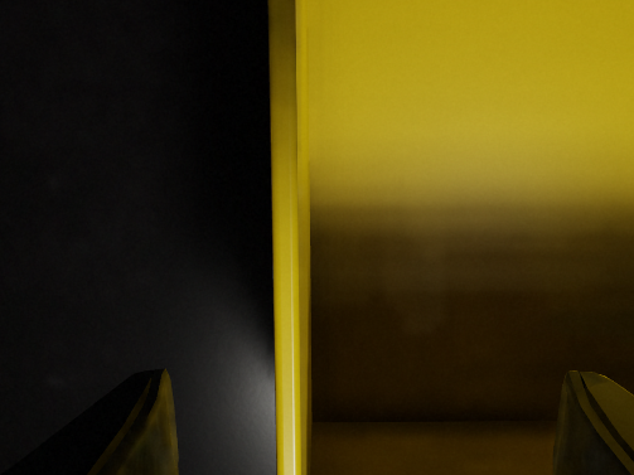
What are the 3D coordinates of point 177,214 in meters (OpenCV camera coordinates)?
(-0.027, -0.004, 0.195)

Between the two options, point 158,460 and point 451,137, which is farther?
point 451,137

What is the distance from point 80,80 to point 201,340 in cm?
5.5

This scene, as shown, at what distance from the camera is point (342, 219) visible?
0.192 metres

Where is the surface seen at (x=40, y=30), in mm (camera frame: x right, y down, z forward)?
(-50, -38, 187)

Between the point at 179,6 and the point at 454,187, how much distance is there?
2.36 inches

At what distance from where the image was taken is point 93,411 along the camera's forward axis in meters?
0.084

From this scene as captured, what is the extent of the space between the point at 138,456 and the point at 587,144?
0.131 metres

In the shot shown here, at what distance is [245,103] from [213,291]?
0.037 m

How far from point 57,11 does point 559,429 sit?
0.127 m

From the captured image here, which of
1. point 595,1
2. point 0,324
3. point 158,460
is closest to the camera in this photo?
point 158,460

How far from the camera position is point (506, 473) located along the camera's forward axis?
0.595 ft

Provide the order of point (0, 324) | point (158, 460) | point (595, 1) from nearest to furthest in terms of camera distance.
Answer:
point (158, 460) → point (595, 1) → point (0, 324)

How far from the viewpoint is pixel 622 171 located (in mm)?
189

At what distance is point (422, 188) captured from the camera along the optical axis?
0.623ft

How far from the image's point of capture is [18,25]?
0.612 ft

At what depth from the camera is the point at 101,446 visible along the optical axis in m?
0.076

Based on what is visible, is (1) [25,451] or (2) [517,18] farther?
(1) [25,451]

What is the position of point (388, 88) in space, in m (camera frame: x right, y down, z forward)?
(0.013, -0.027, 0.185)

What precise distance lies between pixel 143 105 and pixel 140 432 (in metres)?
0.119

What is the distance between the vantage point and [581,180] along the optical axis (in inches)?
7.45

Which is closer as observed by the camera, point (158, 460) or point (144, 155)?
point (158, 460)

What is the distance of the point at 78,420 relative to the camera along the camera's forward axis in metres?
0.082
